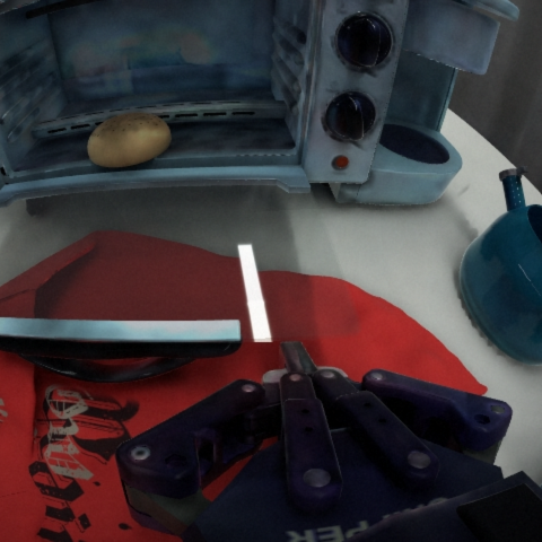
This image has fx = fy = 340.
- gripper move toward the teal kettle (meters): 0.152 right; 0.037 up; 0.012 forward
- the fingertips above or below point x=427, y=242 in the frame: below
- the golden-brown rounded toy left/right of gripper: left
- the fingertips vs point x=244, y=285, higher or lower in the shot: lower
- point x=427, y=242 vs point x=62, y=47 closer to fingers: point x=427, y=242
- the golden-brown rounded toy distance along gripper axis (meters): 0.079
